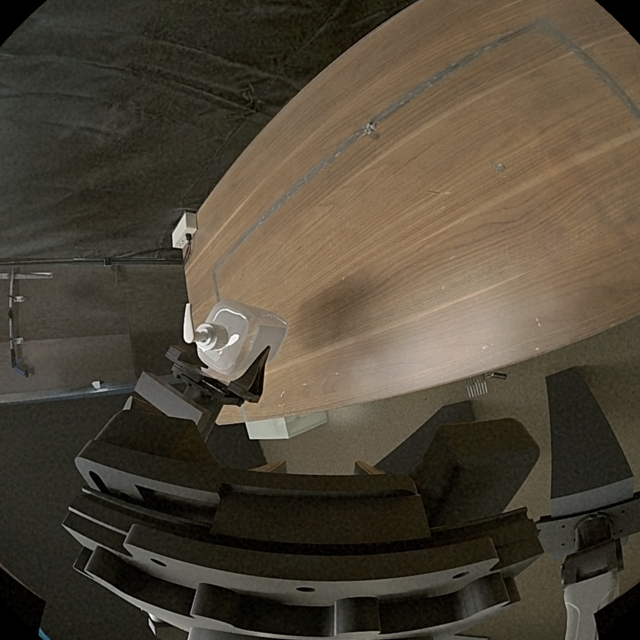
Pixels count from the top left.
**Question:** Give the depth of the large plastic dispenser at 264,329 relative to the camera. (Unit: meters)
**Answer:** 0.387 m

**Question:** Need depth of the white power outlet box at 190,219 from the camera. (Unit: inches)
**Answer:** 36.0 in

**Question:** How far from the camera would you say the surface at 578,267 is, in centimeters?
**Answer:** 26.5 cm

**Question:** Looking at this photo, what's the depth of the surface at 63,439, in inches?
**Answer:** 46.4 in

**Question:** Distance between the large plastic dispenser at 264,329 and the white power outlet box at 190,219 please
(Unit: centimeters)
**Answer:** 74.6 cm

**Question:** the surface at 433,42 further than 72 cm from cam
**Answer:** no

